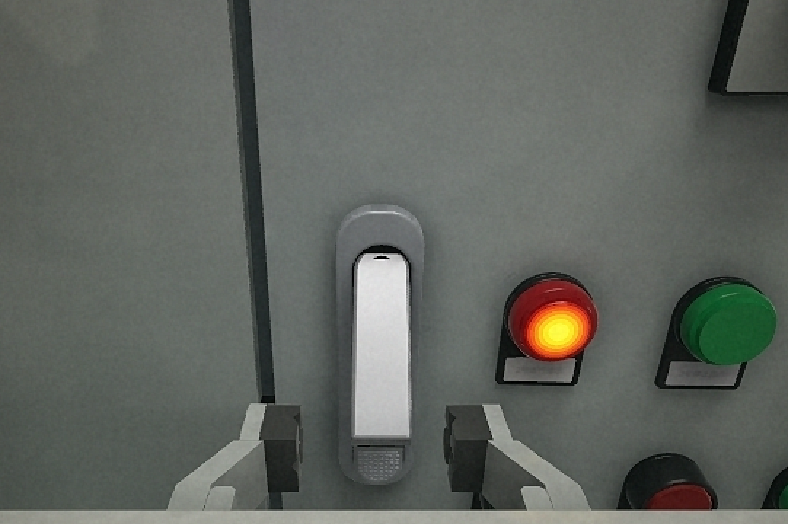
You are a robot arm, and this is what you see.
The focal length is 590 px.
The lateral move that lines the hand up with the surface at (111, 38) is 0.079m left.
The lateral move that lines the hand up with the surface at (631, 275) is 0.093m right.
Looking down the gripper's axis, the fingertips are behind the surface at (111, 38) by 0.058m.
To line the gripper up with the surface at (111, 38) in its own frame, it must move 0.099m up.
